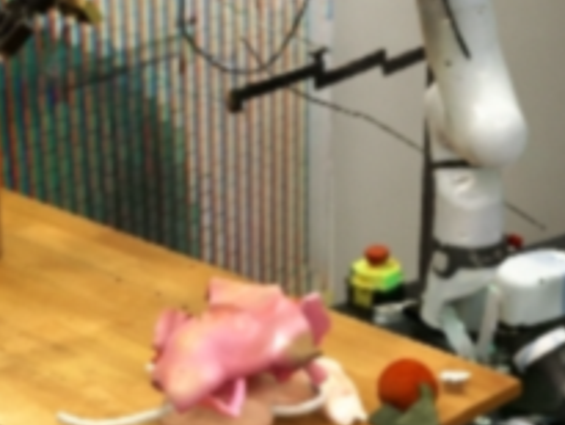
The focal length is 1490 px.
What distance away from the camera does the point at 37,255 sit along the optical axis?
99.27 inches

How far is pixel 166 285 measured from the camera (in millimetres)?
2396

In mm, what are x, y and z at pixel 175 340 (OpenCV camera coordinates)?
(-138, 164, 1909)

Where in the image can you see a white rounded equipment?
(563,285)

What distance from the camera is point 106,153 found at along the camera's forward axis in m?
3.342

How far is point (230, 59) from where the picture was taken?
11.566ft

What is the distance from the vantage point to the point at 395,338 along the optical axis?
2211 millimetres

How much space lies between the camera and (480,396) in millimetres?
2035

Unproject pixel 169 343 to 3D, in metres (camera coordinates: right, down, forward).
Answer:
(-0.145, 0.168, 1.913)

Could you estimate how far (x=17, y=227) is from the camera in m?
2.650

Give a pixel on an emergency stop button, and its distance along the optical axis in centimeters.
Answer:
(376, 269), 260.9 centimeters

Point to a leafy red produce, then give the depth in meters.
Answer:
(420, 418), 1.872 meters

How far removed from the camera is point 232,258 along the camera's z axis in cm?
368.5
